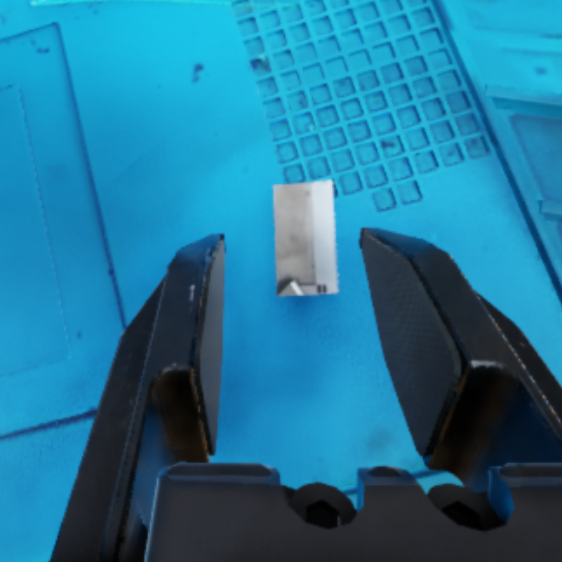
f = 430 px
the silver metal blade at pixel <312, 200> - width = 0.019 m
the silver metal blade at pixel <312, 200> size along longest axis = 0.035 m
